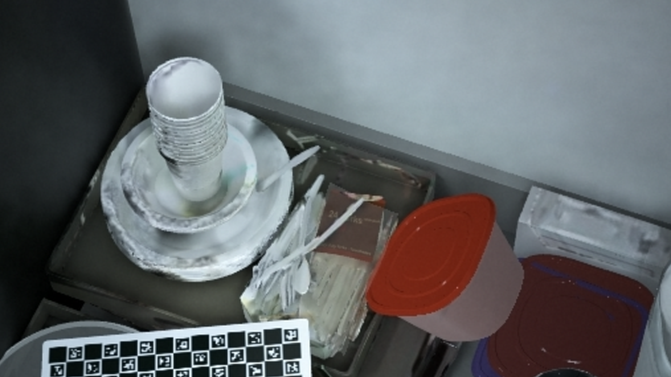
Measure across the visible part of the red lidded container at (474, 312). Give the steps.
True size ≈ 12.5 cm
Edge pixels: (435, 335), (516, 256)
Size in pixels = √((516 − 435)² + (335 − 256)²) = 113 px
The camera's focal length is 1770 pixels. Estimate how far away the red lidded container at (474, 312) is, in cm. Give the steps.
Distance = focal length × true size / size in pixels = 1770 × 12.5 / 113 = 195.8 cm
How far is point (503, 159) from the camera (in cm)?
202.1
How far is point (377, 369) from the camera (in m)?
1.986
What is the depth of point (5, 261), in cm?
195.4
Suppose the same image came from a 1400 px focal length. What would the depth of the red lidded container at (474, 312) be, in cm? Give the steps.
Distance = focal length × true size / size in pixels = 1400 × 12.5 / 113 = 154.9 cm
